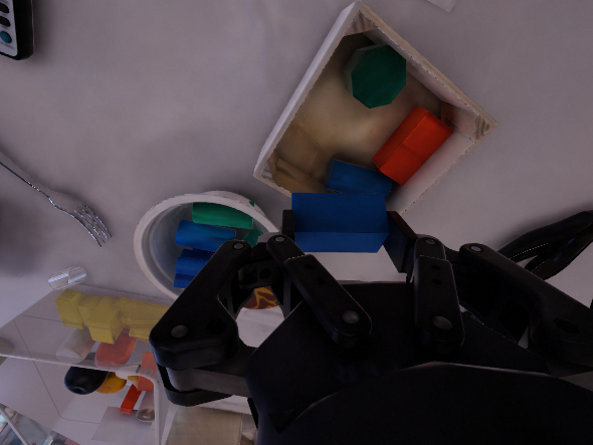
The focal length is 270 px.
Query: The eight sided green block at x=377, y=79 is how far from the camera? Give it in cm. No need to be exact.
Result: The distance from the camera to the eight sided green block at x=377, y=79 is 20cm.
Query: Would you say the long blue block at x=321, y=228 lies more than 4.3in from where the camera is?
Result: Yes
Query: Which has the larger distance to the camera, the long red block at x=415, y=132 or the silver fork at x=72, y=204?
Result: For the long red block at x=415, y=132 versus the silver fork at x=72, y=204, the deeper object is the silver fork.
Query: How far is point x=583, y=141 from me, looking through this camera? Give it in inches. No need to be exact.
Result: In camera coordinates, point x=583, y=141 has a depth of 10in.
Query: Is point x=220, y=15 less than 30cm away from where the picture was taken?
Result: Yes
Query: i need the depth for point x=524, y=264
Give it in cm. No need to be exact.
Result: Measured from the camera, point x=524, y=264 is 35cm away.
